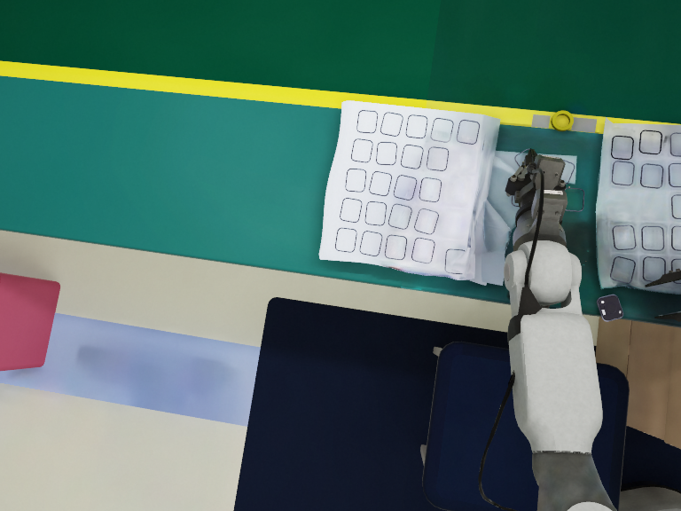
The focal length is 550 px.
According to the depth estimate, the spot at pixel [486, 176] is 1021 millimeters from the camera.
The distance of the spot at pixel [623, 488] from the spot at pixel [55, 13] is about 1871 millimeters.
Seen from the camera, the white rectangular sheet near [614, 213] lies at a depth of 1000 millimeters.
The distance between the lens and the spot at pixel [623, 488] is 1570 millimeters.
